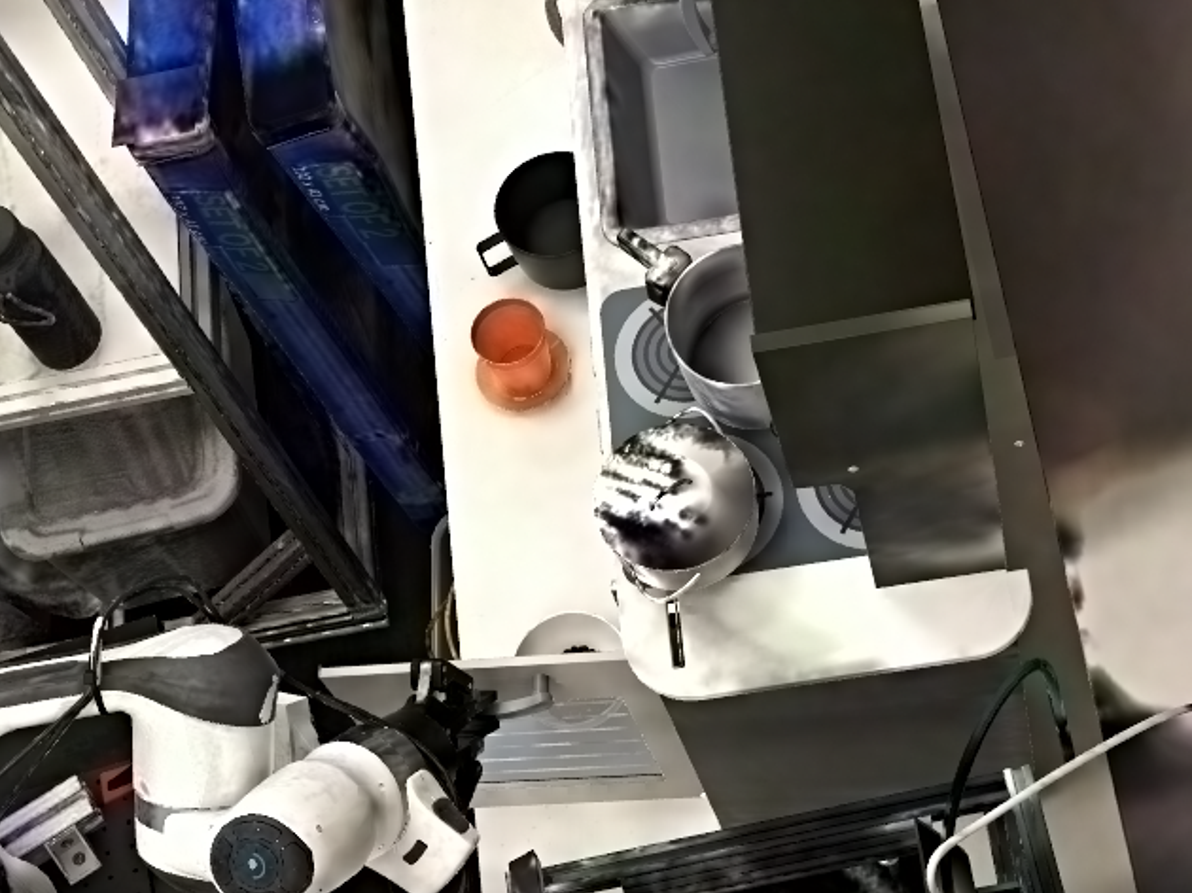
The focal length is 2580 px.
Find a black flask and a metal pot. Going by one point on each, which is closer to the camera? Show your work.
Black flask: at (33, 316), depth ≈ 280.2 cm
Metal pot: at (697, 507), depth ≈ 188.1 cm
Depths: 188.1 < 280.2
Answer: metal pot
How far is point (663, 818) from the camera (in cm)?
237.3
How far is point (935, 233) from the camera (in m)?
1.587
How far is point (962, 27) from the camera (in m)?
2.177
